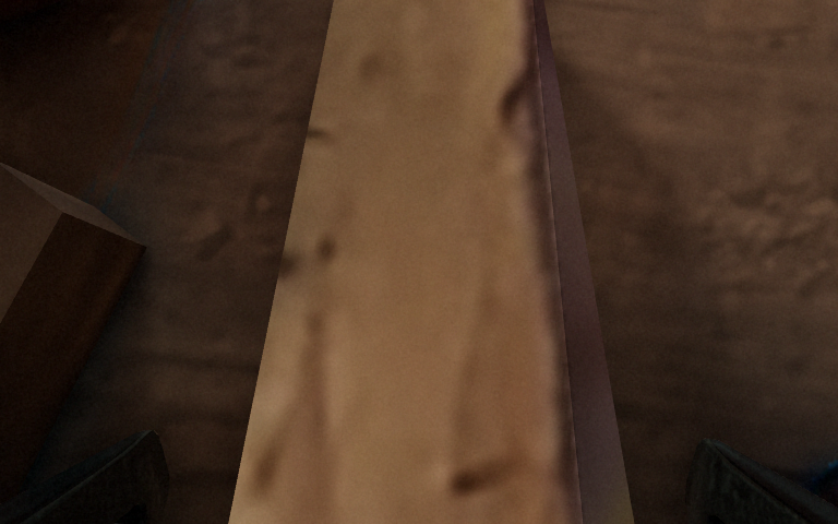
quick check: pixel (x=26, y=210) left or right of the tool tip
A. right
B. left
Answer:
B. left
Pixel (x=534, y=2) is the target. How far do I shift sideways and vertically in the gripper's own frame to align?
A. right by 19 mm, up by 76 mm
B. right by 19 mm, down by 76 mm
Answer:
A. right by 19 mm, up by 76 mm
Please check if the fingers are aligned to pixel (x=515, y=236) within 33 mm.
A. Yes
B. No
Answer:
B. No
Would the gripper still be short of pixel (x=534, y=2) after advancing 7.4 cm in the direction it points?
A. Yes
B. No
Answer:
B. No
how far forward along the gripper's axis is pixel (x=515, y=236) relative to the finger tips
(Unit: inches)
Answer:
0.3 in
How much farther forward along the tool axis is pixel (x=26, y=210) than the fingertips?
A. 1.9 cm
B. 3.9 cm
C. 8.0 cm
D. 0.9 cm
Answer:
A. 1.9 cm
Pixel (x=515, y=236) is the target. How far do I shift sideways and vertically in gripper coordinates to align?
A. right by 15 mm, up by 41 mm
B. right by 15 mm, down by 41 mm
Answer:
A. right by 15 mm, up by 41 mm
